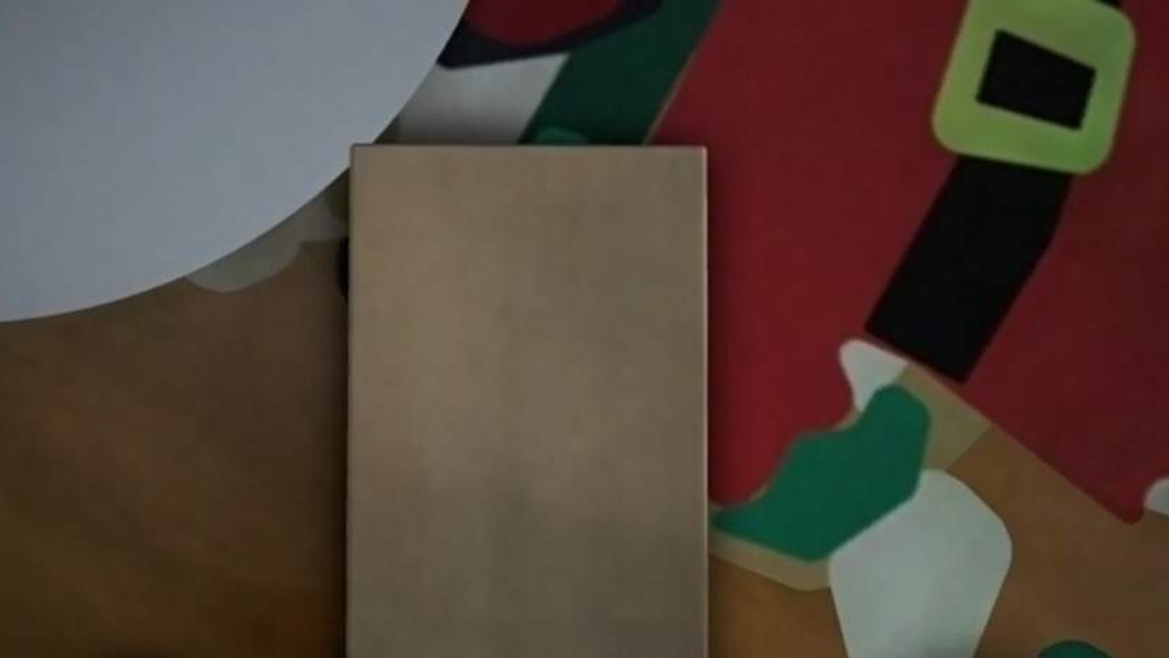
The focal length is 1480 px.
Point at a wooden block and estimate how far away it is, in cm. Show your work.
Position in the image: (492, 458)
Edge pixels: (346, 526), (707, 526)
Size in pixels = 707 - 346 = 361 px
Physical size: about 2.4 cm
Distance = focal length * physical size / size in pixels = 1480 * 2.4 / 361 = 9.8 cm
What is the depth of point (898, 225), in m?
0.115
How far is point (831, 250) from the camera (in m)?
0.115
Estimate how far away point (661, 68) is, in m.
0.115
